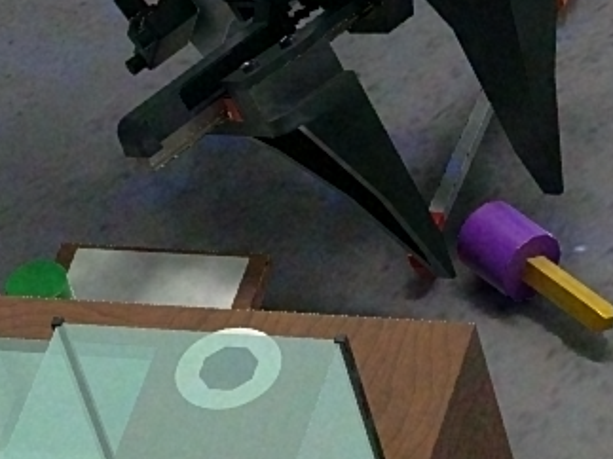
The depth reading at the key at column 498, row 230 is 1.42 m.
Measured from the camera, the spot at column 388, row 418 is 1.29 m away.
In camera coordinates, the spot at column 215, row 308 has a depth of 1.34 m.
